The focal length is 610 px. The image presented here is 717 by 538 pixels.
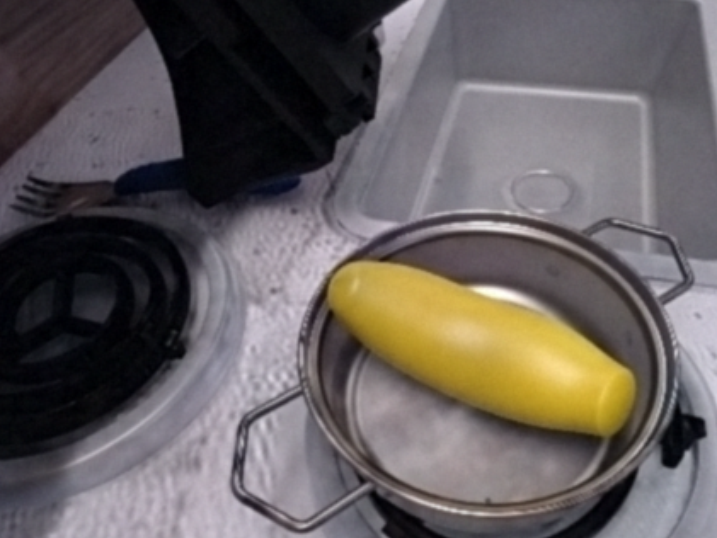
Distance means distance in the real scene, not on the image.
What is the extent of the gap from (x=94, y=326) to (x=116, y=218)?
0.05 meters

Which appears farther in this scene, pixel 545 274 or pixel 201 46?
pixel 201 46

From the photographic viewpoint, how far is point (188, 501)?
0.19m

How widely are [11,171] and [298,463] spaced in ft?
0.76

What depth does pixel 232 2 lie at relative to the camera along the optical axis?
0.660 ft

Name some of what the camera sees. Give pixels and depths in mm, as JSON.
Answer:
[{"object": "yellow banana", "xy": [443, 351], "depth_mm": 161}]

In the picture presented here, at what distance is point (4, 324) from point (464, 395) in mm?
168

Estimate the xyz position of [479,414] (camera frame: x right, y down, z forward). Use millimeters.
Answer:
(36, 43, 175)

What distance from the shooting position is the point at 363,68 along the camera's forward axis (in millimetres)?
230

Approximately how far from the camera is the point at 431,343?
6.37 inches

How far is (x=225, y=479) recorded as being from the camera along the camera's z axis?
0.632ft

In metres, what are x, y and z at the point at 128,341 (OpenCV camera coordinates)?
(-0.078, 0.025, 0.213)

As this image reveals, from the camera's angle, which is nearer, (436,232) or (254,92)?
(436,232)

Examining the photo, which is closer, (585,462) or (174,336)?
(585,462)

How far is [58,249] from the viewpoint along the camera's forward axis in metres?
0.26

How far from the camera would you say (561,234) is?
184mm

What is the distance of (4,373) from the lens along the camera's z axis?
210 mm

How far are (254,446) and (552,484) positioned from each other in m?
0.10
